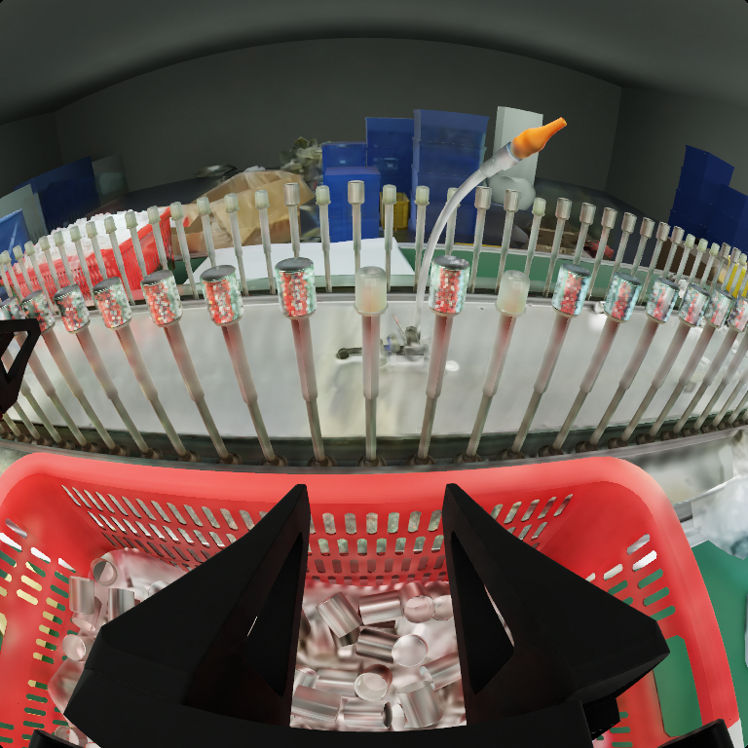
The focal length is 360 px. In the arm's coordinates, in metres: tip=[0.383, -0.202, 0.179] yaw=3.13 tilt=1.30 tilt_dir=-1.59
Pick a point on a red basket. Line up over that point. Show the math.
Red basket: at (599, 520)
Spot straight below the gripper: (372, 617)
Offset right in the picture ≈ 0.175 m
Offset up in the picture ≈ 0.038 m
Picture right, in the arm's axes = (cos(yaw), sin(yaw)) = (cos(3.13), sin(3.13)) = (-1.000, 0.012)
Picture up, in the arm's axes = (-sin(yaw), cos(yaw)) = (-0.012, -1.000)
Move = offset right * picture right + offset up * picture up = 0.175 * (-1.000, 0.012) + 0.038 * (-0.012, -1.000) = (-0.175, -0.036) m
New position = tip + move = (0.383, -0.202) + (-0.175, -0.036) = (0.208, -0.238) m
Distance to move = sqrt((-0.175)^2 + (-0.036)^2) = 0.179 m
Lined up before the move (within 0.02 m)? 0.179 >= 0.02, so no
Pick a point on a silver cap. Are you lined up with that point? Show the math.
Silver cap: at (224, 288)
Spot straight below the gripper: (372, 617)
Offset right in the picture ≈ -0.096 m
Offset up in the picture ≈ 0.142 m
Picture right, in the arm's axes = (cos(yaw), sin(yaw)) = (cos(3.13), sin(3.13)) = (-1.000, 0.012)
Picture up, in the arm's axes = (-sin(yaw), cos(yaw)) = (-0.012, -1.000)
Move = offset right * picture right + offset up * picture up = -0.096 * (-1.000, 0.012) + 0.142 * (-0.012, -1.000) = (0.094, -0.143) m
New position = tip + move = (0.383, -0.202) + (0.094, -0.143) = (0.477, -0.345) m
Distance to move = sqrt(0.094^2 + (-0.143)^2) = 0.171 m
Lined up (within 0.02 m)? 0.171 >= 0.02, so no
